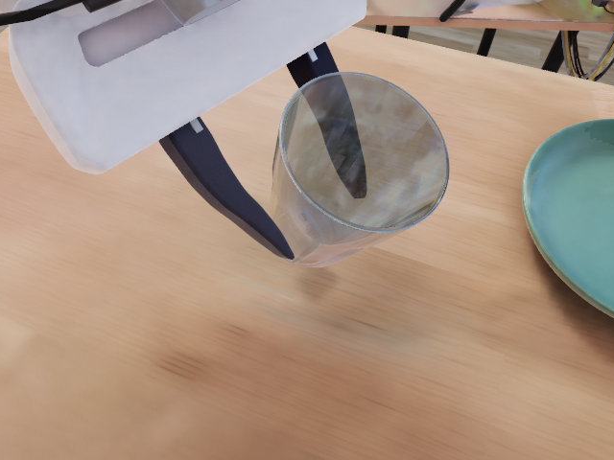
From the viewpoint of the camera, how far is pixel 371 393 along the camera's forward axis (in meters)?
0.287

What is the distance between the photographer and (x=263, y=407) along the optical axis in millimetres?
285

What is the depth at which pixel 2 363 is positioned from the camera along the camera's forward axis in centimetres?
30.6

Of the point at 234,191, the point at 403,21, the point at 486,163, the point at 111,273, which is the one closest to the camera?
the point at 234,191

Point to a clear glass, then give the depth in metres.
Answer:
(352, 194), 0.301 metres

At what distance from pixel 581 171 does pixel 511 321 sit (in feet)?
0.497

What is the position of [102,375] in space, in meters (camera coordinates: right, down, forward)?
(-0.133, 0.094, 0.299)

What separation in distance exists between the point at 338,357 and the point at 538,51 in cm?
198.4

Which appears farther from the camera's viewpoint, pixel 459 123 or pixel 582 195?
pixel 459 123

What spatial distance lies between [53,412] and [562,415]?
31.5cm

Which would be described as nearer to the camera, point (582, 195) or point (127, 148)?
point (127, 148)

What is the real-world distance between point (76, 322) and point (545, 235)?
13.43 inches

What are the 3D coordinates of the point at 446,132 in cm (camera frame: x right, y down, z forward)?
(12.4, -8.6, 40.2)

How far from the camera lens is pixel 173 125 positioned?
0.224 meters

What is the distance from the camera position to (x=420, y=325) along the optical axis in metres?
0.309

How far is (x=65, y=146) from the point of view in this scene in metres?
0.203

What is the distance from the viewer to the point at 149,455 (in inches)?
10.74

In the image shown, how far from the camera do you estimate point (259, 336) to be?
0.309 m
